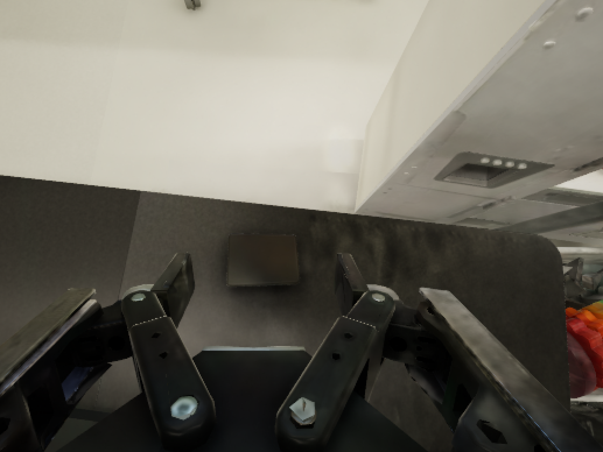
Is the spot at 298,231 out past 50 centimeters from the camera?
No
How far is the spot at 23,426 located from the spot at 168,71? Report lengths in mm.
It's about 1238 millimeters.
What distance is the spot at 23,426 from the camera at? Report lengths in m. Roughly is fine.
Depth: 0.06 meters.
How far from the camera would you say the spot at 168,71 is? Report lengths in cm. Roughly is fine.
It's about 107 centimeters away.
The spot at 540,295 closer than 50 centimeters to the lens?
Yes
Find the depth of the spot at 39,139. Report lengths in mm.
Roughly 1001 millimeters.
